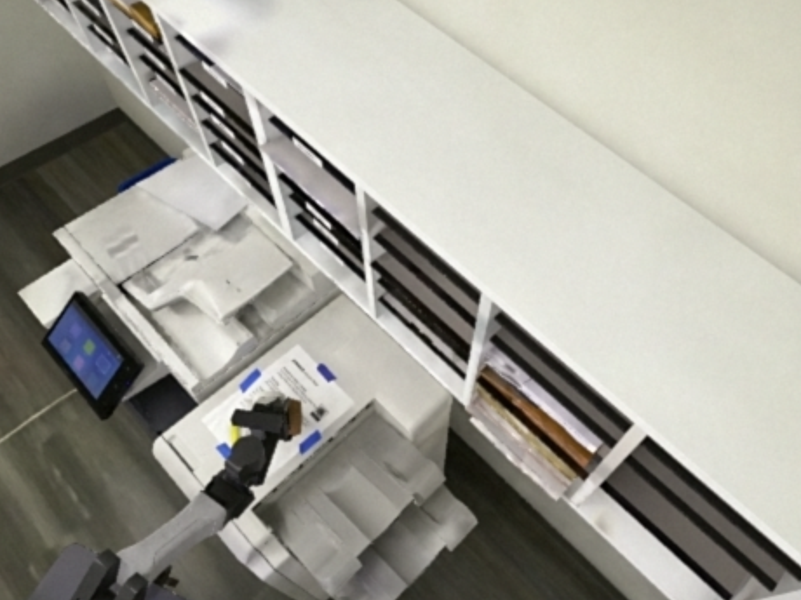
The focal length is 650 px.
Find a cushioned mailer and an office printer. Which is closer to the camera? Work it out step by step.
Cushioned mailer: pixel (547, 421), depth ≈ 96.8 cm
Office printer: pixel (188, 319), depth ≈ 160.2 cm
Depths: 96.8 < 160.2
Closer: cushioned mailer
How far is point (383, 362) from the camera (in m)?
1.612
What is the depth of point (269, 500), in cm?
148.0
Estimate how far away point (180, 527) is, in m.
1.102
